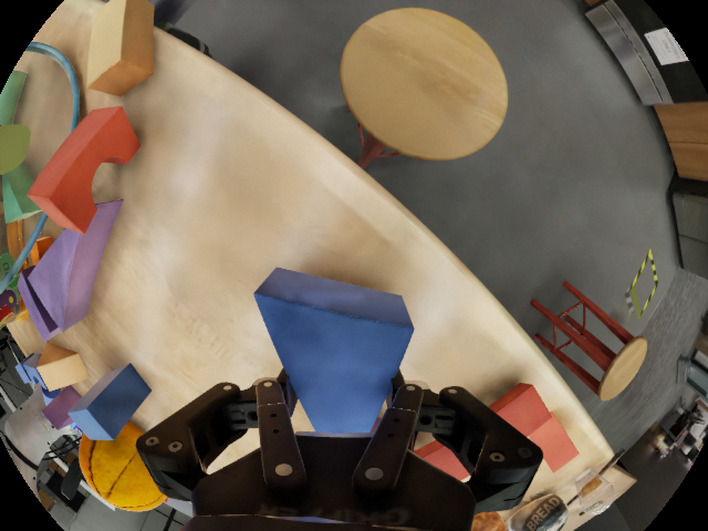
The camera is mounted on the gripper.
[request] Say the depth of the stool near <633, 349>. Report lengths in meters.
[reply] 0.643 meters, roughly.
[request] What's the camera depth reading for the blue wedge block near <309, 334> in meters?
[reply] Roughly 0.119 meters from the viewpoint.
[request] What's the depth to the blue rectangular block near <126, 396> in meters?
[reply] Maybe 0.167 meters.
